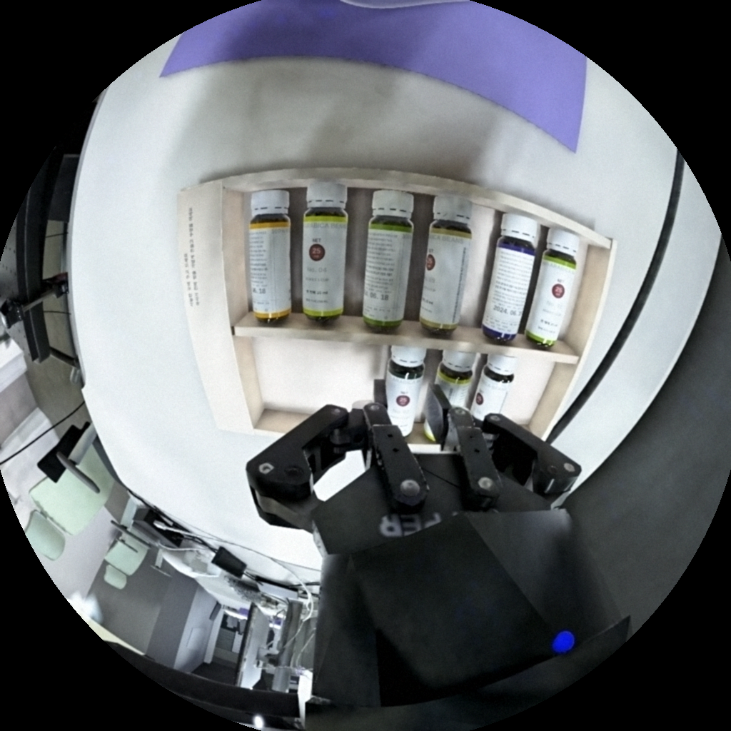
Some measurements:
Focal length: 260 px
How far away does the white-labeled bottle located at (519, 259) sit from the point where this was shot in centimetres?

12.1 cm

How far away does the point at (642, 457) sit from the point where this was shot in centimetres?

19.3 cm

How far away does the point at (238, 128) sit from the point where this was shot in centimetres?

10.7 cm

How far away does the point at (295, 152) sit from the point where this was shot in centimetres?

11.9 cm

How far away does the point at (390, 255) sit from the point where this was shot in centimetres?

12.5 cm

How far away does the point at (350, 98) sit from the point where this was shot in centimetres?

9.9 cm

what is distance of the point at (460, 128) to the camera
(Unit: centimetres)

10.6 cm

